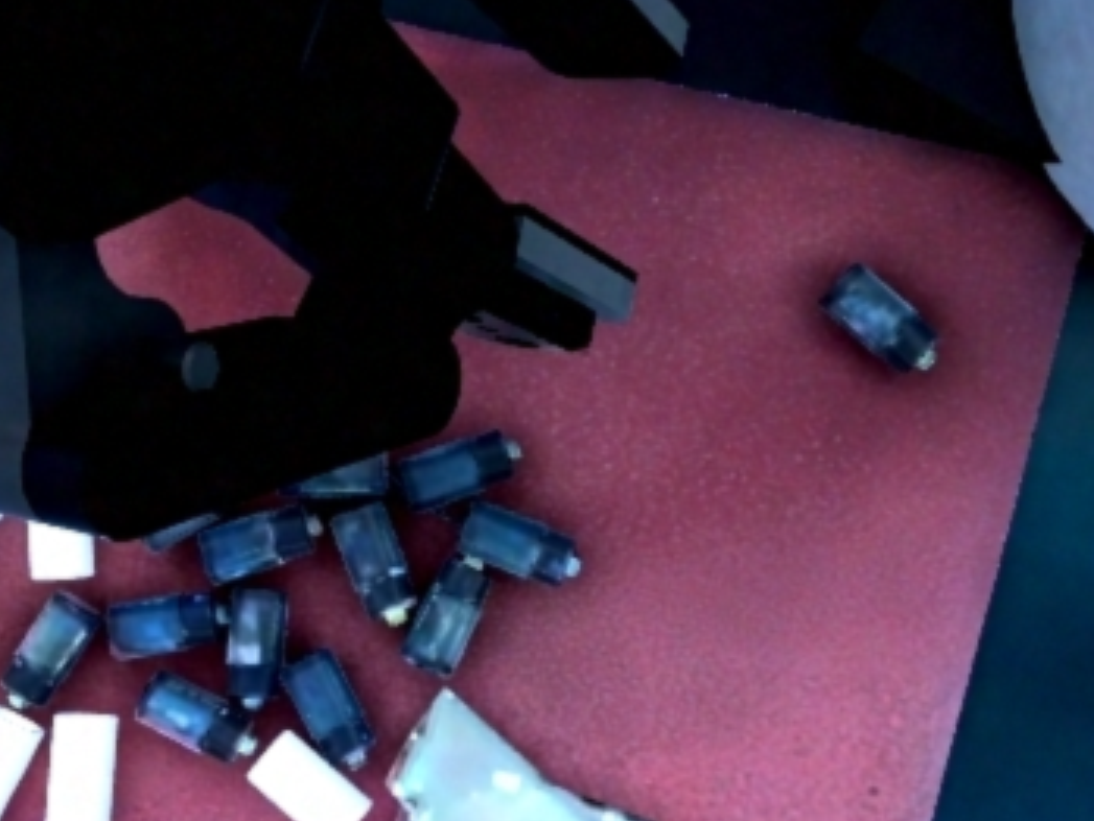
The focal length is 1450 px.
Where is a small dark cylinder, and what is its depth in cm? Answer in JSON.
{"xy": [885, 314], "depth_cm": 30.6}
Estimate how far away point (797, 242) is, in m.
0.320
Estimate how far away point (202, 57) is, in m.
0.130
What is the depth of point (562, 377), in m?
0.322
